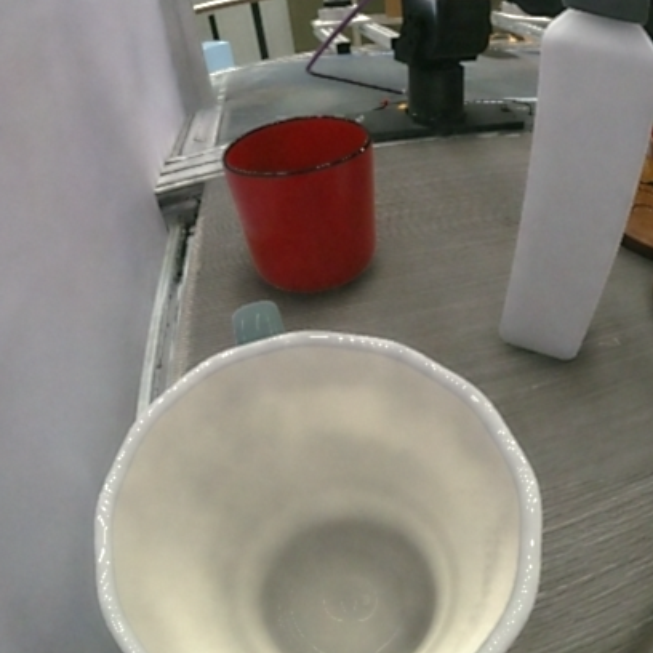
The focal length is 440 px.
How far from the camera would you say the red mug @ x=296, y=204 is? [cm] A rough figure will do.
23 cm

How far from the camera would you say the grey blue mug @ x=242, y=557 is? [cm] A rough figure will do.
13 cm

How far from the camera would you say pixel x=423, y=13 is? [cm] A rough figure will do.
34 cm

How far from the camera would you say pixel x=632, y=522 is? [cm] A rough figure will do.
15 cm

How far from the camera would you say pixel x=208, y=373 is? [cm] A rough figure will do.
10 cm

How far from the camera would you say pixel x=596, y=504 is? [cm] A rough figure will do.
16 cm

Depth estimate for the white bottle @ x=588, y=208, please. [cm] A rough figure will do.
16 cm

